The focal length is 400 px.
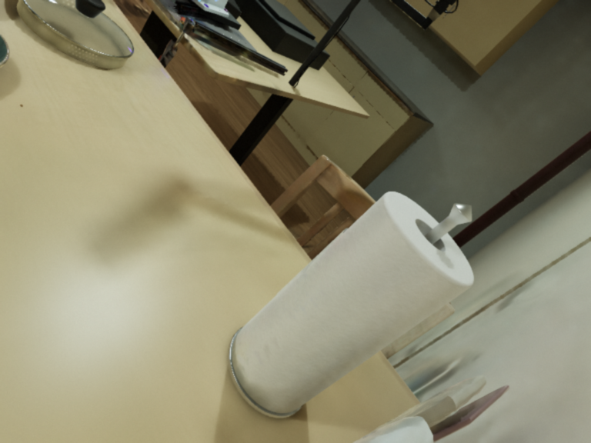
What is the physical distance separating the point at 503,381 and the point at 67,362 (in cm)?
65.9

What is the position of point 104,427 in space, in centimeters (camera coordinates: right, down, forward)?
(-17.4, 18.7, 36.2)

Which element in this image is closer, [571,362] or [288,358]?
[288,358]

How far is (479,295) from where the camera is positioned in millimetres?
1506

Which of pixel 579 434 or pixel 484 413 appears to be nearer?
pixel 579 434

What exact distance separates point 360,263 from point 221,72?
2.711 feet

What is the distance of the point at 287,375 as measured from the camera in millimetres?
446

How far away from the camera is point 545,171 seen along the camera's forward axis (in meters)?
1.13

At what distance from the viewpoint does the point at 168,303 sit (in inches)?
19.74

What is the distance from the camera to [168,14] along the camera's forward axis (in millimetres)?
1056

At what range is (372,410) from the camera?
617mm

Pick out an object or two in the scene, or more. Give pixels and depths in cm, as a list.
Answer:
- white paper towel roll [319, 314]: 41.1 cm
- glass lid [79, 19]: 73.9 cm
- dark pole [532, 181]: 114.4 cm

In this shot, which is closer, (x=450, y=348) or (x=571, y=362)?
(x=571, y=362)

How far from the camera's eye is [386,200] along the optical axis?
39.1cm

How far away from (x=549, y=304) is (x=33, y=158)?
987mm

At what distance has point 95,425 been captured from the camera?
35.9 centimetres

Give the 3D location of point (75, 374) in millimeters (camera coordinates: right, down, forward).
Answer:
(-208, 144, 376)

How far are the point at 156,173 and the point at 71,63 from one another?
10.70 inches
